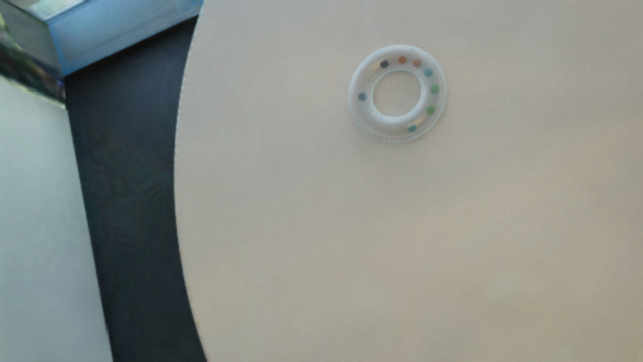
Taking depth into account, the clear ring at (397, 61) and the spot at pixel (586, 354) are 26.9 centimetres apart.
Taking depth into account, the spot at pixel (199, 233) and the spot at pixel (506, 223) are 27.0 centimetres apart.
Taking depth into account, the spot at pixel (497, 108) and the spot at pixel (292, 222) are 19.7 centimetres apart.
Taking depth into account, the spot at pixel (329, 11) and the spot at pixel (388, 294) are 26.0 centimetres apart.
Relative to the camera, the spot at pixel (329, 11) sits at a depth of 60.4 centimetres.
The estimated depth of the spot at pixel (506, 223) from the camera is 51.6 centimetres.
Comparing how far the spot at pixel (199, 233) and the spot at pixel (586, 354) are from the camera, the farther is the spot at pixel (199, 233).
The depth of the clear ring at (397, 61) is 55.2 centimetres.
